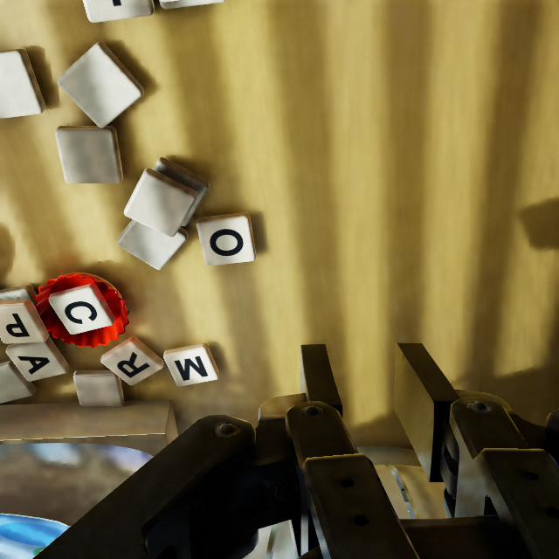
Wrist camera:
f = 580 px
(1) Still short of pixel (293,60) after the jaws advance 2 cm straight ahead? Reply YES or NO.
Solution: YES
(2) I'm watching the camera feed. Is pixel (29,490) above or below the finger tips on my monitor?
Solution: In the camera image, pixel (29,490) is below the finger tips.
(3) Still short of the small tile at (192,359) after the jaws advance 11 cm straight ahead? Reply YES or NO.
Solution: NO
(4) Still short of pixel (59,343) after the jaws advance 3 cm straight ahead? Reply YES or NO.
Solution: YES
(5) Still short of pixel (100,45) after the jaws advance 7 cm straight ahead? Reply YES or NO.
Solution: NO
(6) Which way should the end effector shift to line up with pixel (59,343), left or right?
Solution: Pretty sure it's left.
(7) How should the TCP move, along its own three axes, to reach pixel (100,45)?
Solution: The fingertips will meet pixel (100,45) after a gripper-frame move of 7.4 cm to the left, 9.2 cm up and 2.7 cm forward.
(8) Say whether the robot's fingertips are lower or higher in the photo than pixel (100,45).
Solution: In the photo, the robot's fingertips appear lower than pixel (100,45).
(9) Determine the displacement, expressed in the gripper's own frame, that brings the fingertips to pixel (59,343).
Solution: The fingertips will meet pixel (59,343) after a gripper-frame move of 11.1 cm to the left, 1.7 cm down and 6.9 cm forward.
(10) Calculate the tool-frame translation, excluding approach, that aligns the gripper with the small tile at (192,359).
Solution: It's 5.7 cm to the left and 2.3 cm down in the gripper's frame.
